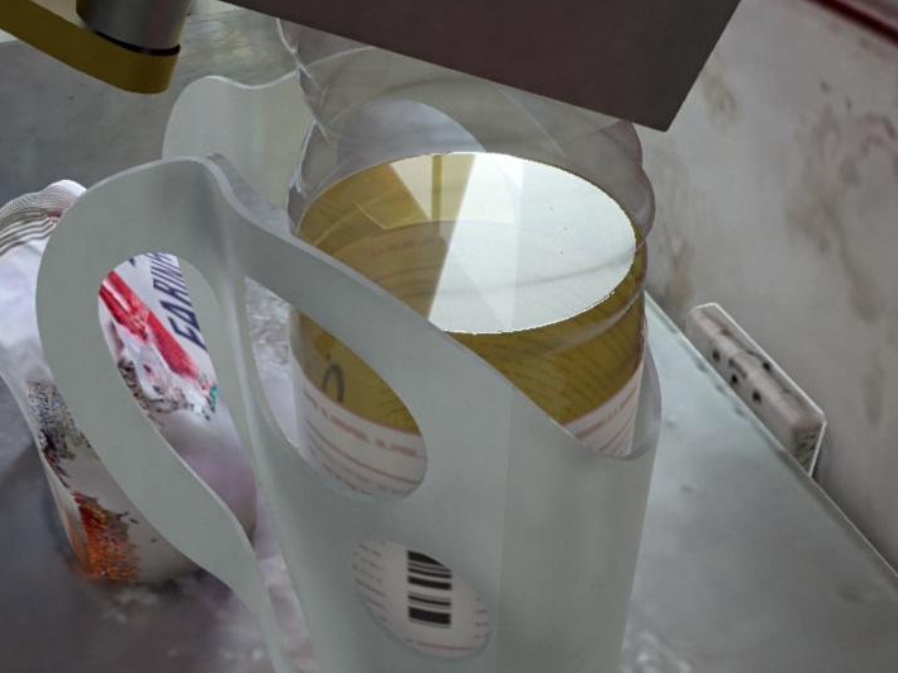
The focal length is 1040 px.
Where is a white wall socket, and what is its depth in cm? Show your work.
Pixel: (752, 388)
Endpoints: (694, 306), (819, 447)
Span in the image = sqrt((819 - 694)**2 + (447 - 306)**2) = 188 px
Real span ~ 8.2 cm
Distance = focal length * real span / span in the image = 1040 * 8.2 / 188 = 45.4 cm
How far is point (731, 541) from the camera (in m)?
0.37
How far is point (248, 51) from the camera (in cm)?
73.2
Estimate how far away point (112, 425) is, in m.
0.23
